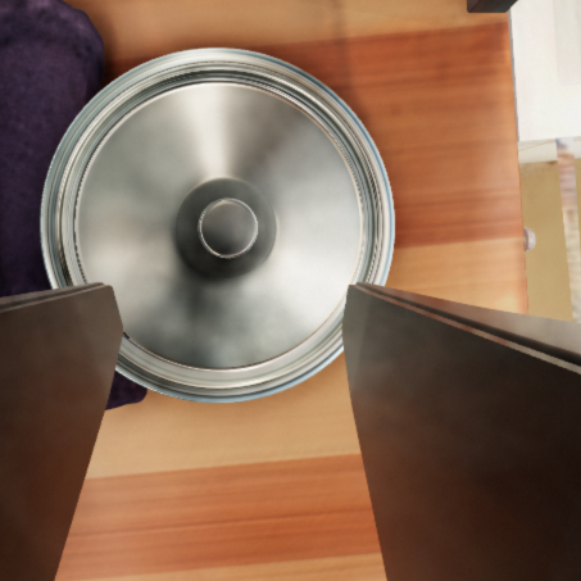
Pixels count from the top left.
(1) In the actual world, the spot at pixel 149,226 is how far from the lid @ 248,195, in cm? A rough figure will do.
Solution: roughly 3 centimetres
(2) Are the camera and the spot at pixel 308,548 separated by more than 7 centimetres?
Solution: yep
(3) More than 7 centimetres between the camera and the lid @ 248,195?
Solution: yep
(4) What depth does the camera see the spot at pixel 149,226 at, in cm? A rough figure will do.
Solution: roughly 14 centimetres
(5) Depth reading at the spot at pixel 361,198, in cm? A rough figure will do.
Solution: roughly 16 centimetres
